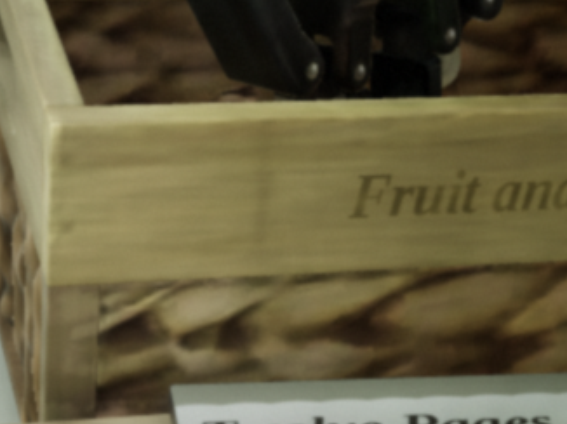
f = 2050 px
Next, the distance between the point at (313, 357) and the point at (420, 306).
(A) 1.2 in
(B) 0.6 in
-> A
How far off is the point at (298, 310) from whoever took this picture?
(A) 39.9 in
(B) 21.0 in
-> B
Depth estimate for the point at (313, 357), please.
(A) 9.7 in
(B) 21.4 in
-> B
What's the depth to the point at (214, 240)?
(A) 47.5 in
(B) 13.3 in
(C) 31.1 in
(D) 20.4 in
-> D
